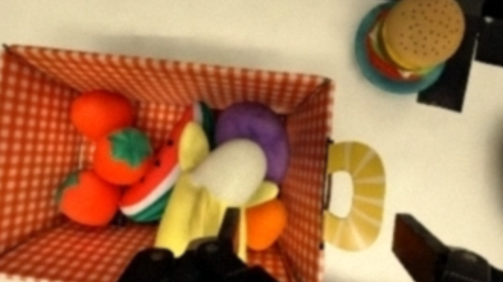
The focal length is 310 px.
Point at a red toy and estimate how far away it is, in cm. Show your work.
Location: (96, 112)
Edge pixels: (74, 125), (127, 99)
Size in the image = sqrt((127 - 74)**2 + (125 - 99)**2) = 59 px
Physical size ~ 5.3 cm
Distance = focal length * physical size / size in the image = 310 * 5.3 / 59 = 27.8 cm
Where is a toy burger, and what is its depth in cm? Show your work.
Location: (409, 25)
Edge pixels: (399, 1), (452, 54)
Size in the image = sqrt((452 - 399)**2 + (54 - 1)**2) = 75 px
Physical size ~ 6.7 cm
Distance = focal length * physical size / size in the image = 310 * 6.7 / 75 = 27.7 cm
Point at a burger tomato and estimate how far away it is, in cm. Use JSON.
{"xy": [384, 69], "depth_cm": 31.3}
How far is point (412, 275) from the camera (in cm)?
13.4
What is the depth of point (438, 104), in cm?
33.1
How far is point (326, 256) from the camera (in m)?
0.325
